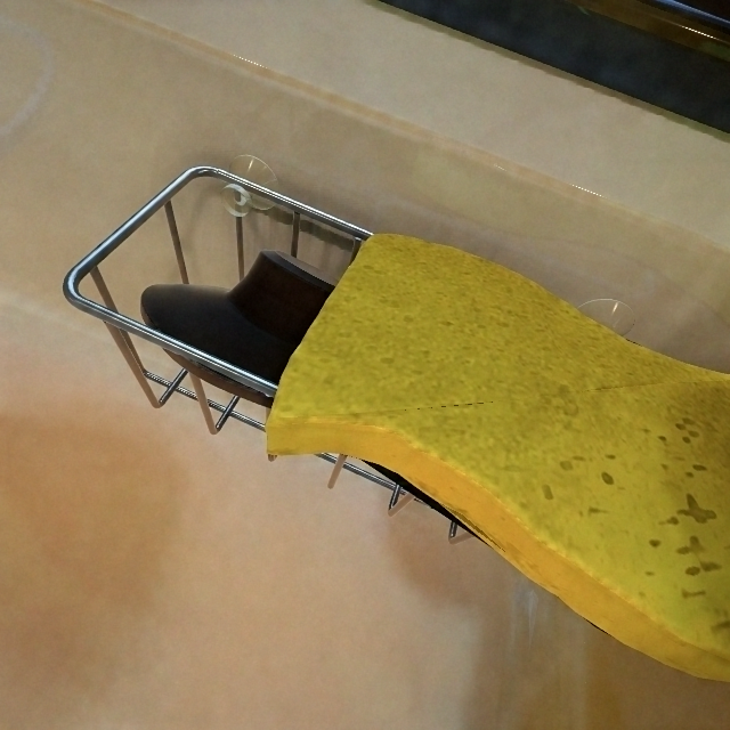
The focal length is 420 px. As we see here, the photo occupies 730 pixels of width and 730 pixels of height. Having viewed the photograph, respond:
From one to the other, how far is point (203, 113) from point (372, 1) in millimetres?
63

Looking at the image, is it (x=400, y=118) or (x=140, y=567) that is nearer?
(x=400, y=118)

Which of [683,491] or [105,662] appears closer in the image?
[683,491]

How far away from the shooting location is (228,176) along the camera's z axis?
0.143m

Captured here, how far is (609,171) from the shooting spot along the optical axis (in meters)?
0.120

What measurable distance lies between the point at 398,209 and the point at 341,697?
0.200m

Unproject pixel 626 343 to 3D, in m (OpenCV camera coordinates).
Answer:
(0.068, -0.005, 0.110)

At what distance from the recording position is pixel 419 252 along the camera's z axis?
117mm

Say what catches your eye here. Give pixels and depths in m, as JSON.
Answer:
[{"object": "wire sink caddy", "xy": [114, 324], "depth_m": 0.106}, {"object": "yellow sponge", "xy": [618, 504], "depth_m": 0.079}]

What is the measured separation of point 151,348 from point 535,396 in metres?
0.224

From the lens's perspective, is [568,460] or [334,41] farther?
[334,41]

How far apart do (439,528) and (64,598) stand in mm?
179

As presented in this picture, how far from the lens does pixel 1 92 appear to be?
0.539ft

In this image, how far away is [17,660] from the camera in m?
0.173

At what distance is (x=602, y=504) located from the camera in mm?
78

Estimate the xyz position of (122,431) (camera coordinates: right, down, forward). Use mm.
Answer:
(-133, 37, 232)

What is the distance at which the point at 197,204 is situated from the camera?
0.569ft

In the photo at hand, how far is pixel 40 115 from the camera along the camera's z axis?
16.6cm
